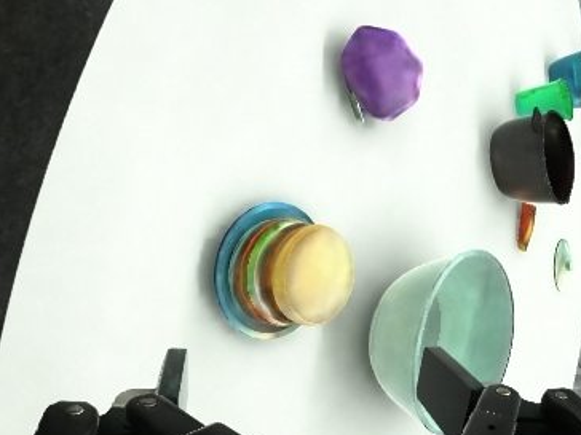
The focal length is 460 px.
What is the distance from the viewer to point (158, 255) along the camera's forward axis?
287mm

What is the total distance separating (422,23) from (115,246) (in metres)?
0.418

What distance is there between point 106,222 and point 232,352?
0.423 feet

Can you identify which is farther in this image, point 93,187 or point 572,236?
point 572,236

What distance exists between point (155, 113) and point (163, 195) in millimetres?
56

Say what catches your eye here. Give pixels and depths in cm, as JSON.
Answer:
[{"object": "black toy cooking pot", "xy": [529, 142], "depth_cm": 49.4}, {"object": "purple toy", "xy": [396, 66], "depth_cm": 35.5}]

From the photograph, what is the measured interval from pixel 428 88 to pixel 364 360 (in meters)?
0.294

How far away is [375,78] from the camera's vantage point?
363mm

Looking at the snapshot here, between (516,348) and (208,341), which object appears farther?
(516,348)

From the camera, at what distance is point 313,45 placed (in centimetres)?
38.0

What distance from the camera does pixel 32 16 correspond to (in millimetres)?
920

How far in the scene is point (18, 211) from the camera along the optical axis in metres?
0.890

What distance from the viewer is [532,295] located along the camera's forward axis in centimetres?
61.9

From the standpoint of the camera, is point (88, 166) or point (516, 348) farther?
point (516, 348)

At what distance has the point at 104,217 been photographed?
0.267 metres

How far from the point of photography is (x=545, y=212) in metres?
0.659

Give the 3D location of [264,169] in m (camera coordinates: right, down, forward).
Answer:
(-0.019, -0.036, 0.340)

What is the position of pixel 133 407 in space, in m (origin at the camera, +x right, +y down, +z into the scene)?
(-0.038, 0.046, 0.100)
